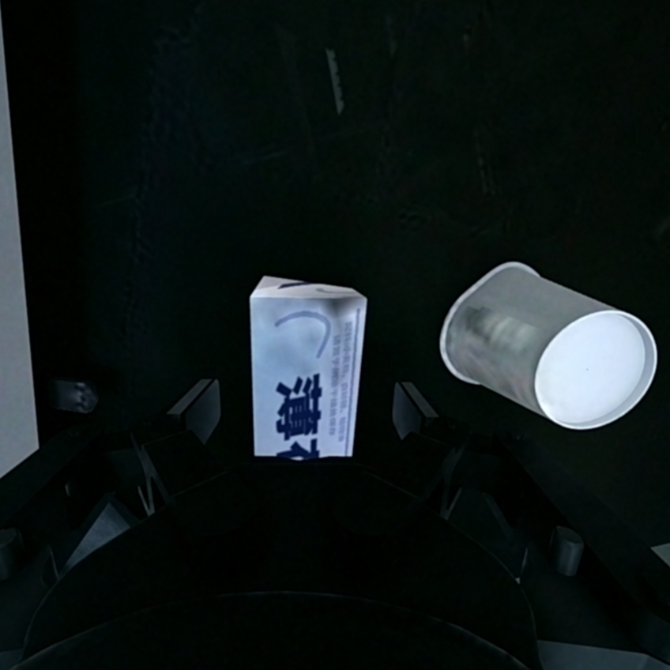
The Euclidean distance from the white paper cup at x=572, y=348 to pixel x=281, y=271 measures 16 cm.
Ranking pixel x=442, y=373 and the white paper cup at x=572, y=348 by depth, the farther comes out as pixel x=442, y=373.
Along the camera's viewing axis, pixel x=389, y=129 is 17 cm out.
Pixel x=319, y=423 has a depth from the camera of 15 cm.
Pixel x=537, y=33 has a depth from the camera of 17 cm.
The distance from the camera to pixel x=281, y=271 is 19 cm.
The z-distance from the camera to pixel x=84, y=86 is 16 cm.
